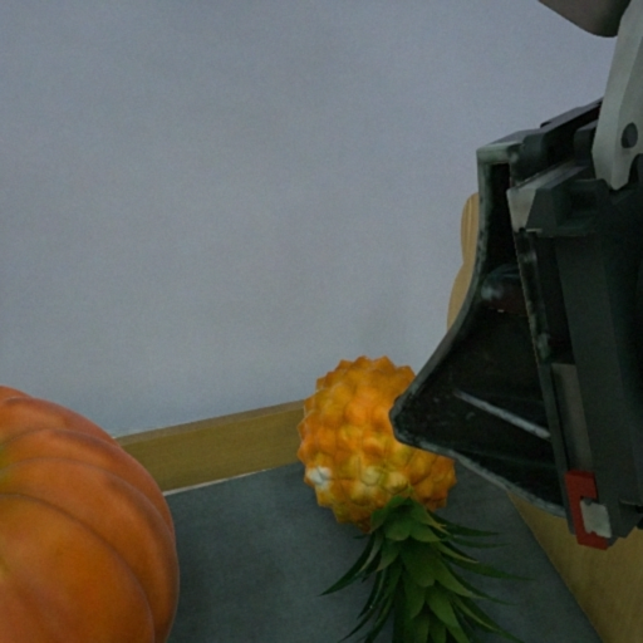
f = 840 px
Depth estimate for the orange pineapple at (361,396), please.
Approx. 19.3 inches
What's the range from the camera to point (428,614)?
Approx. 16.9 inches
Give me the depth of point (161,500).
Approx. 17.2 inches
Work out how far point (579,124) is from the camera's viewpoint.
Approx. 7.8 inches
Based on this photo, what's the distance between the orange pineapple at (361,396) and point (614,161)?
Approx. 12.8 inches
Estimate the distance from the camera to point (614,161).
Approx. 6.9 inches
